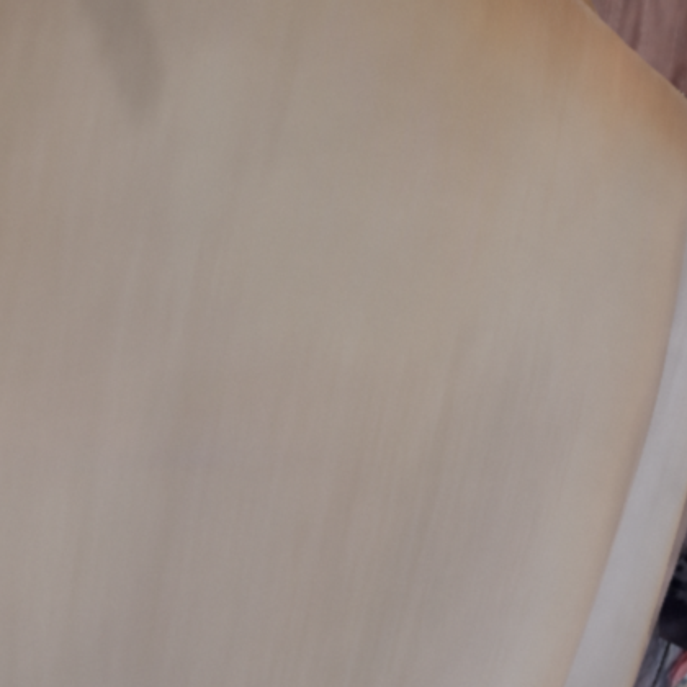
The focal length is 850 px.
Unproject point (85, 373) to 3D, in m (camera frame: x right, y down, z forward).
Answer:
(-0.058, 0.007, 0.186)

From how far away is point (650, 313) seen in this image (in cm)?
42.5

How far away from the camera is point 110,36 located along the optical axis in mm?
172

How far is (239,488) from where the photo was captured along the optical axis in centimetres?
22.5

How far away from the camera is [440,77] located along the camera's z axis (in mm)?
245

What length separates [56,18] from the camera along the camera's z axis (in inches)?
6.46

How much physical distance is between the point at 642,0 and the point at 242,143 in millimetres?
1150

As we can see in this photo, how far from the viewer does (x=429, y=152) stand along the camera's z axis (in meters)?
0.249

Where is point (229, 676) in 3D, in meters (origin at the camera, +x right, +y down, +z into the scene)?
(-0.032, 0.099, 0.237)

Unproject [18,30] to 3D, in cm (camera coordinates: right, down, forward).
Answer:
(-6.7, -6.6, 15.9)

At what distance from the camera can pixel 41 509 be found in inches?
7.24

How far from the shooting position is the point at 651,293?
422mm

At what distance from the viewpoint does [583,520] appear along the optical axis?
412 mm
